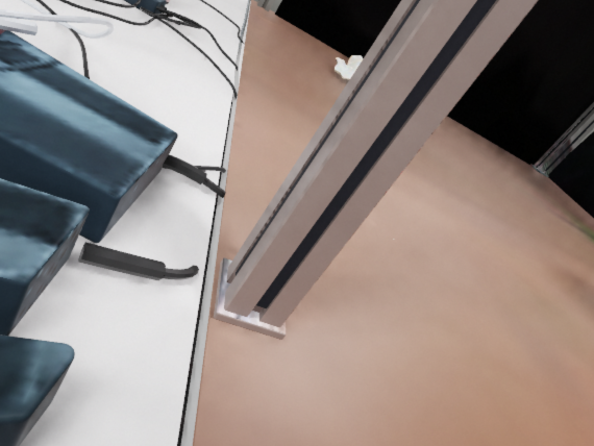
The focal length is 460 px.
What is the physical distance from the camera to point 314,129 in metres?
0.66

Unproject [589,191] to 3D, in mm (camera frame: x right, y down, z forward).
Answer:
(924, -117, 1501)

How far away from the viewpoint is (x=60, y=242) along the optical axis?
21.1 cm

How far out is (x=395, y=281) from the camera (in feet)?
1.44

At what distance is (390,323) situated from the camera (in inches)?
15.00

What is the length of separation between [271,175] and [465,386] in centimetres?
25.3

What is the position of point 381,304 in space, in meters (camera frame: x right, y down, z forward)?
(0.069, 0.065, 0.396)

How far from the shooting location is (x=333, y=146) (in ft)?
0.73

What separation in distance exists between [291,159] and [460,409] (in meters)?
0.30

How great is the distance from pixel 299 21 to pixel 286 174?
1012mm

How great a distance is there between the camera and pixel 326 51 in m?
1.27

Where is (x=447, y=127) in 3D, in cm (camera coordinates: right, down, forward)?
(43.8, -29.3, 134.4)

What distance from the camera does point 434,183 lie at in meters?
0.78

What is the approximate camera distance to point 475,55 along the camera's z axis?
0.663 ft

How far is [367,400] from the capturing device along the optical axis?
30.0cm

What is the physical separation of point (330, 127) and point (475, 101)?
144.5cm

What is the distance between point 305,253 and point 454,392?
0.597 feet
